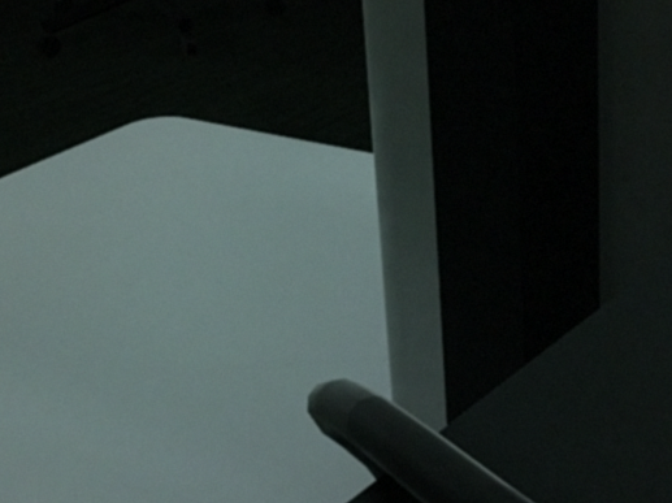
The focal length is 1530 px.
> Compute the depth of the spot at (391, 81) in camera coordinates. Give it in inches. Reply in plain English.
About 16.1 inches from the camera.
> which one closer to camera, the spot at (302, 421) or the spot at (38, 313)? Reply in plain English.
That's the spot at (302, 421).
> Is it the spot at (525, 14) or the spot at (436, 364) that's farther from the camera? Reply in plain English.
The spot at (436, 364), by depth.
